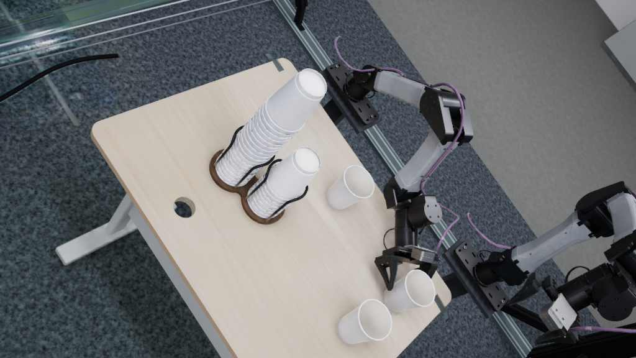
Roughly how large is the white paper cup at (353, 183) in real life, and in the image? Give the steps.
True size ≈ 12.8 cm
Endpoints: (325, 196), (371, 176)
Size in the image = sqrt((371 - 325)^2 + (196 - 176)^2) = 50 px
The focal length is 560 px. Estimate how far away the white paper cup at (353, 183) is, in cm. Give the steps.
Depth = focal length * true size / size in the image = 560 * 12.8 / 50 = 143.4 cm
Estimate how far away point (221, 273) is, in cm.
119.0
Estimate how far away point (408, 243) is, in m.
1.359
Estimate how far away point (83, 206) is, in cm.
183.5
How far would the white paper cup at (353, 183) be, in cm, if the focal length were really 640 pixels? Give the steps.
Depth = focal length * true size / size in the image = 640 * 12.8 / 50 = 163.8 cm
